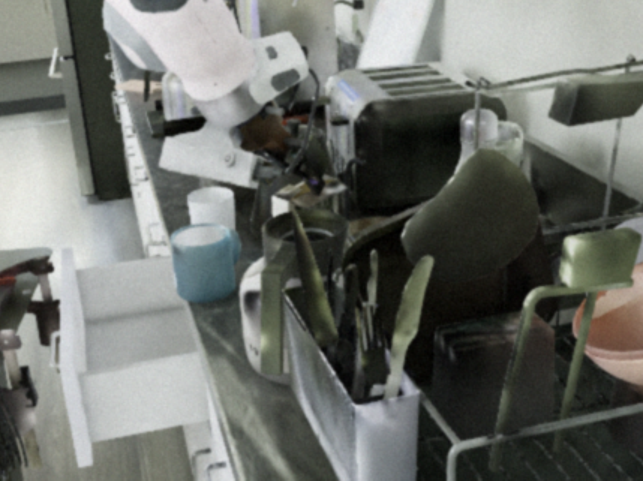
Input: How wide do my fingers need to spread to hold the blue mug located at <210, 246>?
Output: 3.5 in.
